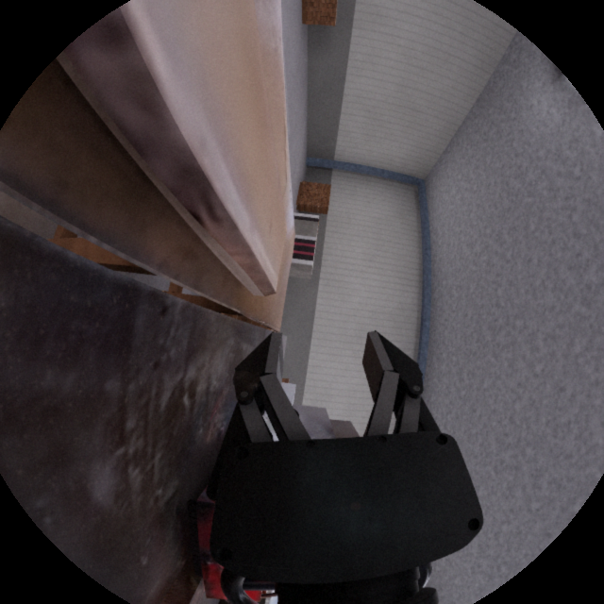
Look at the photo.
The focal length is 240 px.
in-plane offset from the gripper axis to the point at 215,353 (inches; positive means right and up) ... -5.5, -4.6
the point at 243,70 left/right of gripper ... left
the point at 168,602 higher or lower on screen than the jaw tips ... lower
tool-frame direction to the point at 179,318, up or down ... down
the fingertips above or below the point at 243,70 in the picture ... below
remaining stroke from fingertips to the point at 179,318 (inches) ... 2.3
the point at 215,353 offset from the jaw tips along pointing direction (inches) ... 5.1
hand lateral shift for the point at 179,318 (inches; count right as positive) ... -5.4
